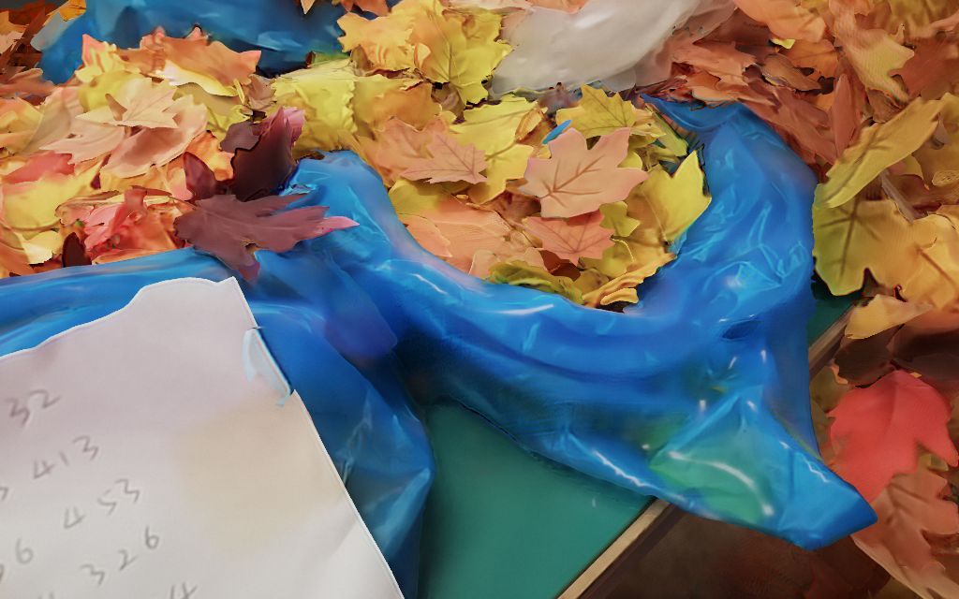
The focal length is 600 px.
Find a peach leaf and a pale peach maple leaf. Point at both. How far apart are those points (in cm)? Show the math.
Peach leaf: at (569, 168), depth ≈ 42.9 cm
Pale peach maple leaf: at (150, 113), depth ≈ 40.1 cm
Offset across the image ≈ 28.5 cm
Depth offset = 42.9 - 40.1 = 2.8 cm
Straight-line distance = √(offset across the image² + depth offset²) = √(28.5² + 2.8²) = 28.6 cm
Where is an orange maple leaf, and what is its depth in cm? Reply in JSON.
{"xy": [569, 241], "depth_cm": 38.5}
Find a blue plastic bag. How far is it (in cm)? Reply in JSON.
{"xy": [662, 430], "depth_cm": 32.6}
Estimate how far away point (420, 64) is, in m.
0.525
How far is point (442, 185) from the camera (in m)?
0.466
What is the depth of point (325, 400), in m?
0.276
